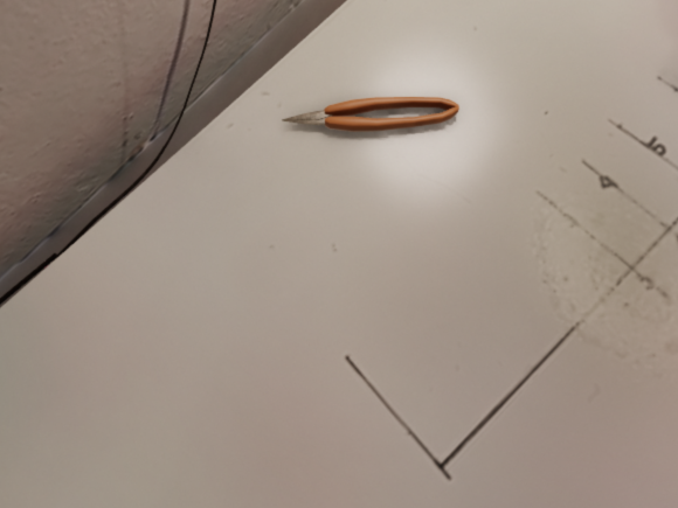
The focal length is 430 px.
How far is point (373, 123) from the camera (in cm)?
25.5
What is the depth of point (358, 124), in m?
0.26
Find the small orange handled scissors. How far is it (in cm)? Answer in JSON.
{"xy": [330, 112], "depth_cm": 26.1}
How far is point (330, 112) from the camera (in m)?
0.26
